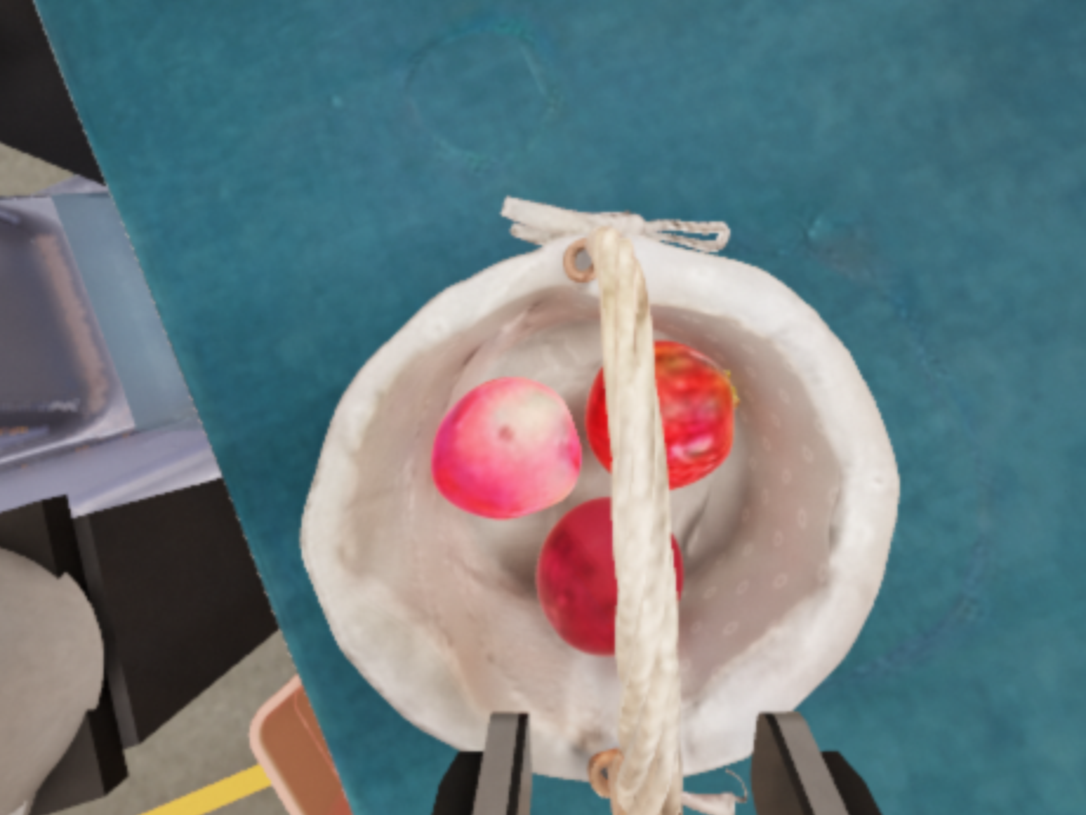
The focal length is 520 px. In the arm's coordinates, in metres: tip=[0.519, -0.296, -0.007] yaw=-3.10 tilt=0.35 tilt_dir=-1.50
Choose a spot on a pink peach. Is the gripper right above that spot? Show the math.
Pink peach: pixel (531, 469)
Spot straight below the gripper: (644, 763)
Gap right in the picture ≈ -0.035 m
Gap up in the picture ≈ 0.027 m
Picture right, in the arm's axes = (cos(yaw), sin(yaw)) = (cos(-3.10), sin(-3.10)) = (-0.999, -0.042)
Picture up, in the arm's axes = (-sin(yaw), cos(yaw)) = (0.042, -0.999)
Move = gap right * picture right + gap up * picture up = -0.035 * (-0.999, -0.042) + 0.027 * (0.042, -0.999) = (0.036, -0.026) m
Target = tip + move = (0.519, -0.296) + (0.036, -0.026) = (0.555, -0.322) m
Distance to move = sqrt(0.036^2 + (-0.026)^2) = 0.044 m
Lined up (within 0.02 m)? 0.044 >= 0.02, so no
